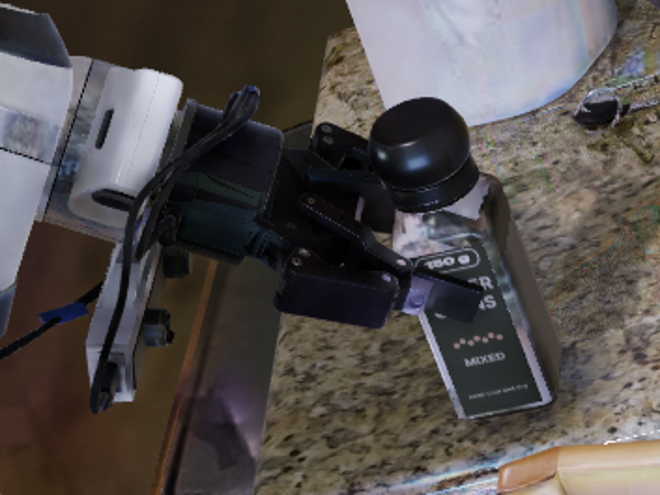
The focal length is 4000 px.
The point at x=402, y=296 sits two hundred two centimetres from the camera.
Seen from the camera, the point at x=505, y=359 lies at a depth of two hundred six centimetres.
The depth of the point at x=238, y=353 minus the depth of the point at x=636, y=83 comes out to fifty-one centimetres.
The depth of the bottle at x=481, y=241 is two hundred two centimetres.
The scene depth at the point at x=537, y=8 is two hundred thirty-two centimetres.
